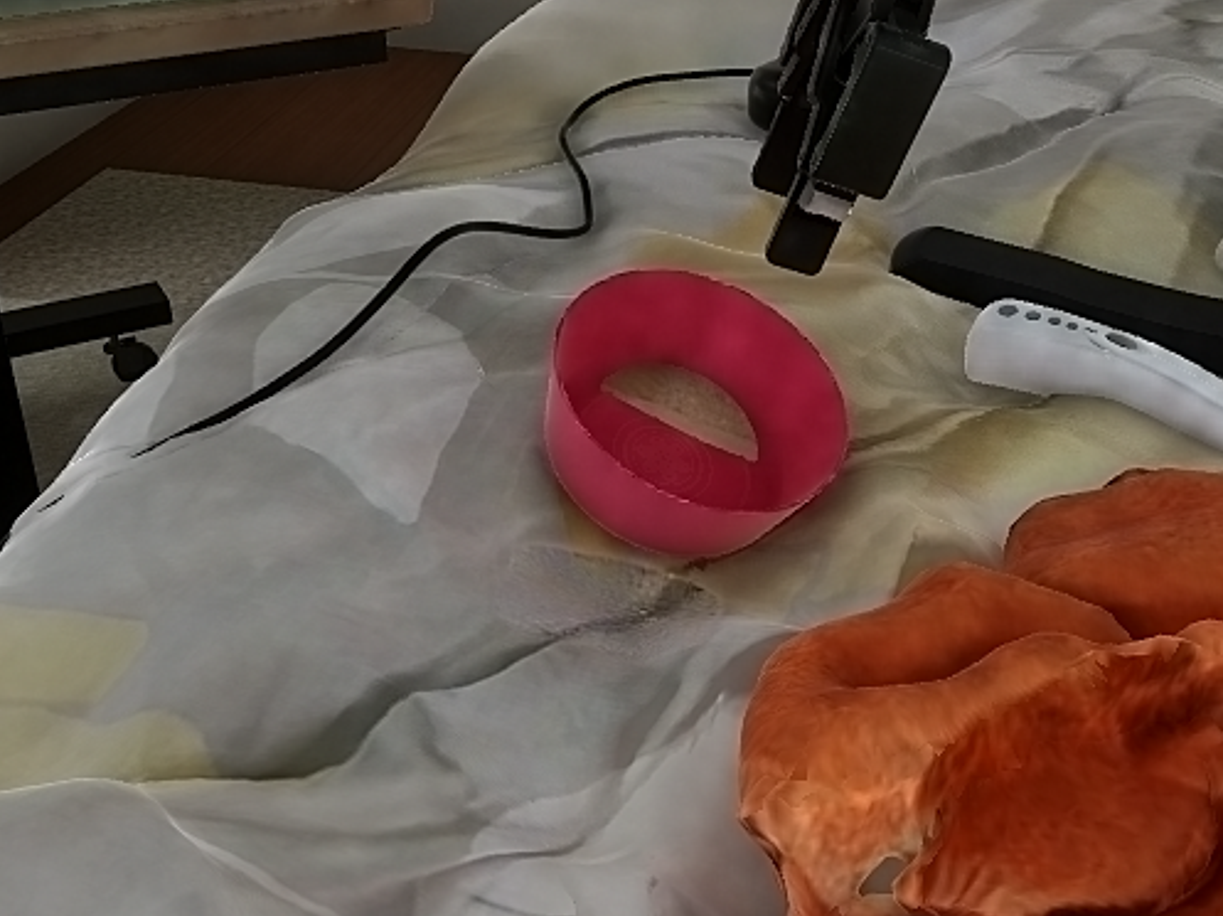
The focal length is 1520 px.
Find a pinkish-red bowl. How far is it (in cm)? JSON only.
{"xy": [641, 474], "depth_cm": 59.1}
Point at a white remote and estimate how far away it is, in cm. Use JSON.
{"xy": [1175, 397], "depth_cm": 64.7}
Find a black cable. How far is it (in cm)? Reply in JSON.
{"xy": [335, 343], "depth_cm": 62.3}
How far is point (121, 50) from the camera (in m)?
0.804
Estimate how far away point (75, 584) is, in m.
0.509
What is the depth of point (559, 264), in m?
0.757
